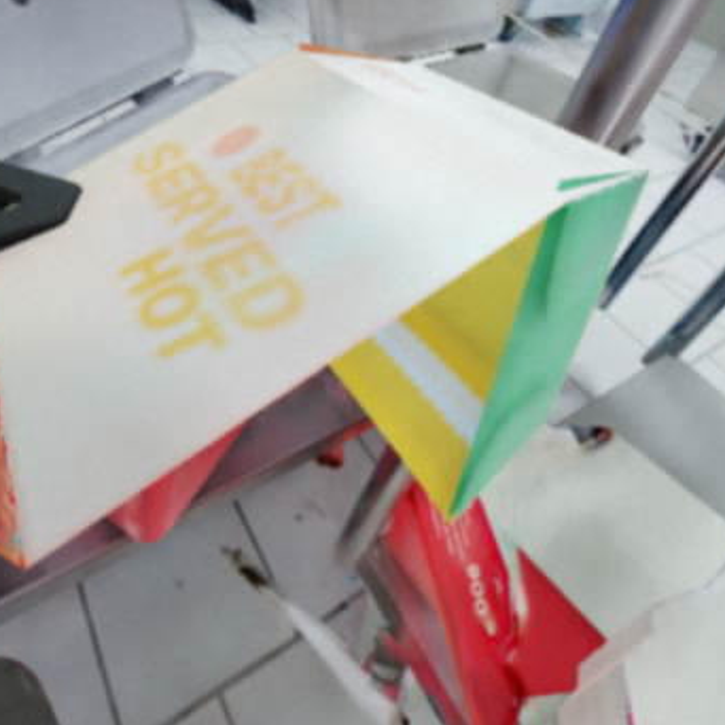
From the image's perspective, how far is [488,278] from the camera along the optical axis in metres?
0.197

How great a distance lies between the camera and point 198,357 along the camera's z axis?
0.355 feet

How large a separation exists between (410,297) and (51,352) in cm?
7.4

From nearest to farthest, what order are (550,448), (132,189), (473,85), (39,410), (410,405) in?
1. (39,410)
2. (132,189)
3. (410,405)
4. (550,448)
5. (473,85)

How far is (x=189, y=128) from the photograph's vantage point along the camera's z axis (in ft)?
0.490

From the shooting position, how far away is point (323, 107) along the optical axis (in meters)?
0.141

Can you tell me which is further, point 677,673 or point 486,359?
point 677,673

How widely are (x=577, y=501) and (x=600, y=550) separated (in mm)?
40

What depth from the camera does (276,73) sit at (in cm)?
15.6

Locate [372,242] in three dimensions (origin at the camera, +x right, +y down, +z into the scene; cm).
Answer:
(0.2, -2.5, 11.3)

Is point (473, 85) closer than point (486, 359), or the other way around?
point (486, 359)

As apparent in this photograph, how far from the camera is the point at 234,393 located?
0.338 ft

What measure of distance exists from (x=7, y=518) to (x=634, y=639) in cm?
45.5

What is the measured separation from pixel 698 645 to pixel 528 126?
399 mm

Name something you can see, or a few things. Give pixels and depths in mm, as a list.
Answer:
- cardboard box (240, 283): 115 mm
- red flat cartons (494, 609): 575 mm

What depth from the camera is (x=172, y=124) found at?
0.153 meters

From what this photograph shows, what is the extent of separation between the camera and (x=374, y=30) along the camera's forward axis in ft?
2.115

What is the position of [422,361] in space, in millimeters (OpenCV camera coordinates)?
(19, -5, 214)
